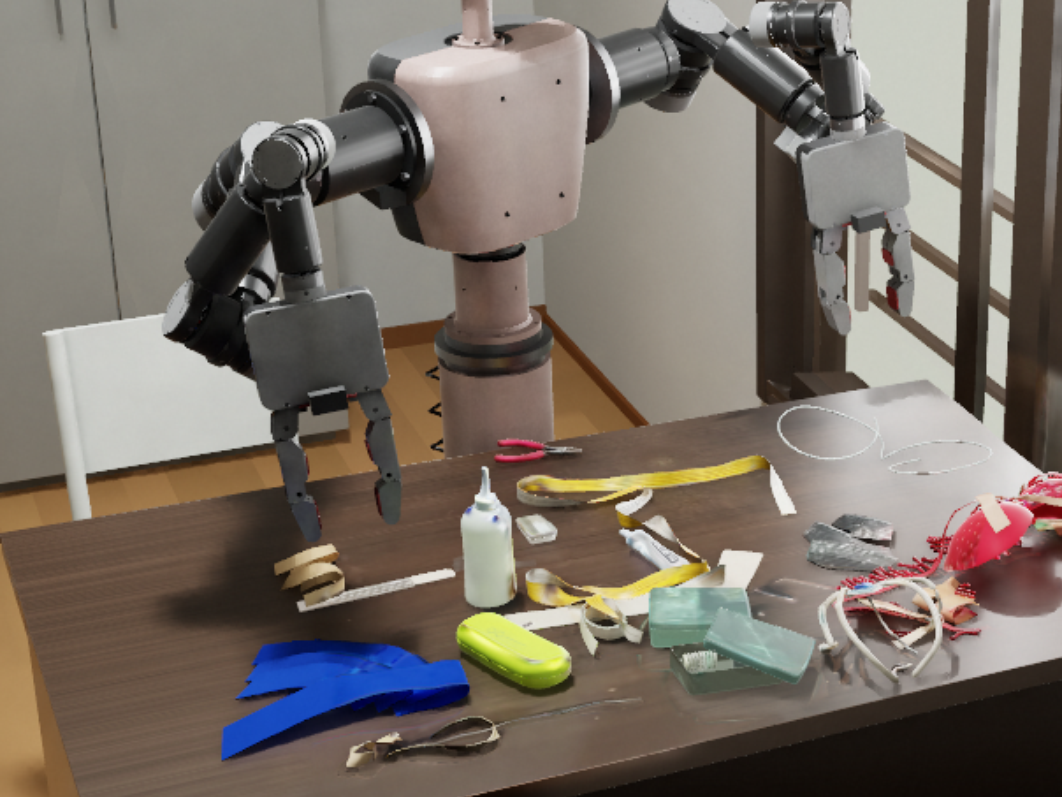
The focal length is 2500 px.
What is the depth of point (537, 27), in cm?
334.6
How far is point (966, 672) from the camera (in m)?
2.81
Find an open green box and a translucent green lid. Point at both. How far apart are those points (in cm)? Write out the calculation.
Open green box: at (720, 674), depth ≈ 276.1 cm
Translucent green lid: at (779, 651), depth ≈ 278.5 cm
Offset across the image ≈ 7.1 cm
Depth offset = 278.5 - 276.1 = 2.4 cm
Total distance = sqrt(offset across the image^2 + depth offset^2) = sqrt(7.1^2 + 2.4^2) = 7.5 cm
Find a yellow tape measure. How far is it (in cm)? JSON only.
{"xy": [537, 590], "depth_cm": 297.7}
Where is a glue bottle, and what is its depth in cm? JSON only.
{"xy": [486, 528], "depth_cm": 291.7}
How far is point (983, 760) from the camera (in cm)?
295.6
